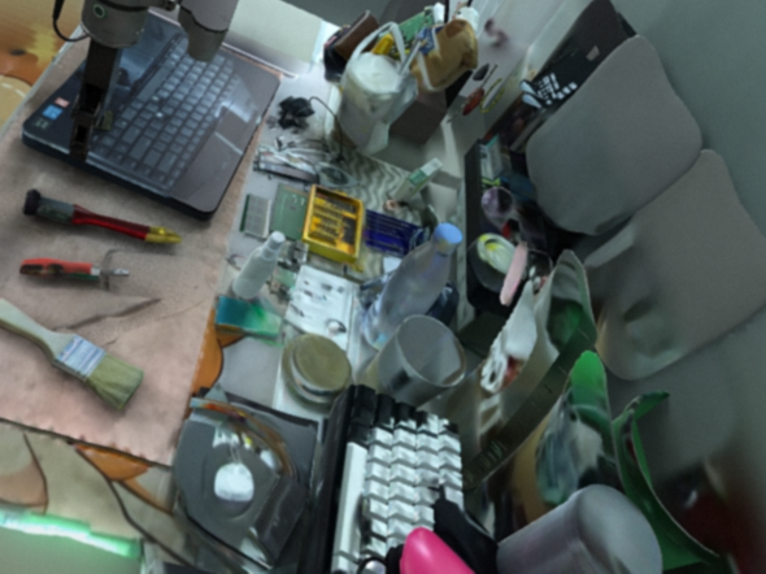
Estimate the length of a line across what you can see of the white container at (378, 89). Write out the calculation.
Actual span ≈ 10.7 cm
Edge pixels: (345, 70), (407, 106)
Apparent span = √((407 - 345)² + (106 - 70)²) = 72 px
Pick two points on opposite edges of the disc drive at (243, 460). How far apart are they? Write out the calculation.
Actual span ≈ 14.4 cm
Edge pixels: (226, 559), (254, 401)
Apparent span = √((254 - 226)² + (559 - 401)²) = 160 px
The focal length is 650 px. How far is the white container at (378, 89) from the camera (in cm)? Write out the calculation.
Distance = focal length × actual span / apparent span = 650 × 10.7 / 72 = 96.6 cm
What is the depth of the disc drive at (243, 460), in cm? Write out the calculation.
Distance = focal length × actual span / apparent span = 650 × 14.4 / 160 = 58.5 cm
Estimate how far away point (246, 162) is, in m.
0.920
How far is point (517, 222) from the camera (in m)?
0.868
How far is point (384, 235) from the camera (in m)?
0.926
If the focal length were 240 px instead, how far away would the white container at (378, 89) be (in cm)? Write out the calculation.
Distance = focal length × actual span / apparent span = 240 × 10.7 / 72 = 35.7 cm
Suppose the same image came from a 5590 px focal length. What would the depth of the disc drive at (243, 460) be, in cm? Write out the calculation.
Distance = focal length × actual span / apparent span = 5590 × 14.4 / 160 = 503.1 cm
